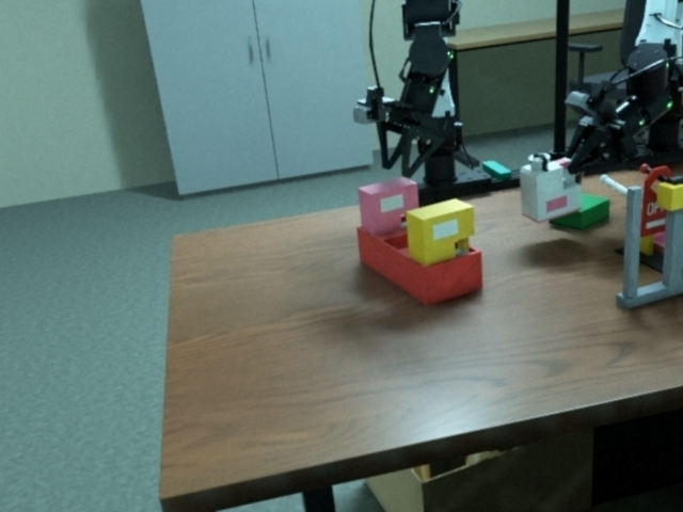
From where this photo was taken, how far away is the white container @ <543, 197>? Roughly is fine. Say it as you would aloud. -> Forty-five inches
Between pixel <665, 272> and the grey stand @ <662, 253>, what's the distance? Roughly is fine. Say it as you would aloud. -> Five inches
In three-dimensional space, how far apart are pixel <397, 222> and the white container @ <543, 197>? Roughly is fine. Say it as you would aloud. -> Nine inches
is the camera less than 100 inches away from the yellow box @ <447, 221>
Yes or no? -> Yes
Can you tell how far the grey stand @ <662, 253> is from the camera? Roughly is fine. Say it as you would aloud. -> Forty-three inches
